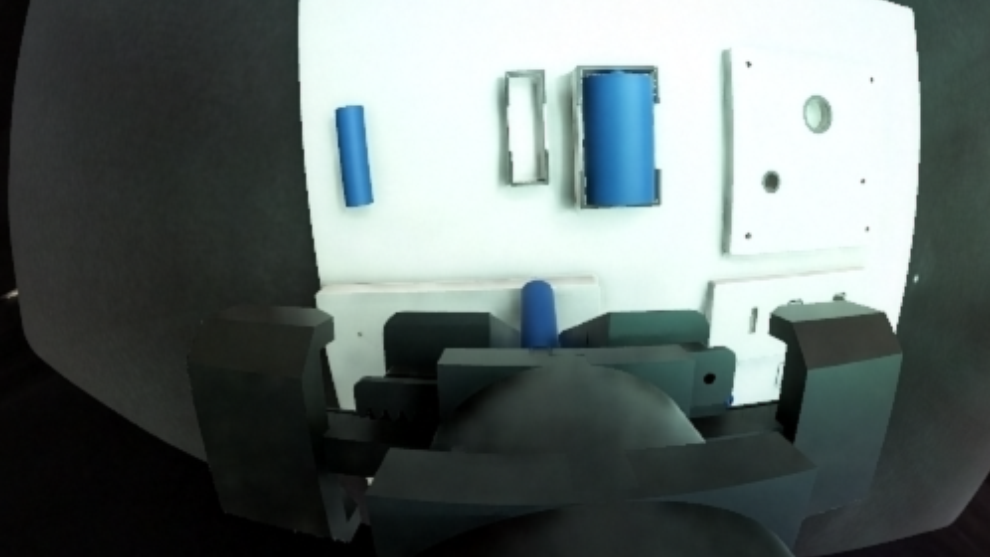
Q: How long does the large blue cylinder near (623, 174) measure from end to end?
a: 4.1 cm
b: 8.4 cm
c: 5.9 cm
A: c
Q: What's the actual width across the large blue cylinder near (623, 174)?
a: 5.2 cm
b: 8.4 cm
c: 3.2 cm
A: c
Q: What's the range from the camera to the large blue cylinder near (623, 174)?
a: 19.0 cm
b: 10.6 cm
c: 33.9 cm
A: a
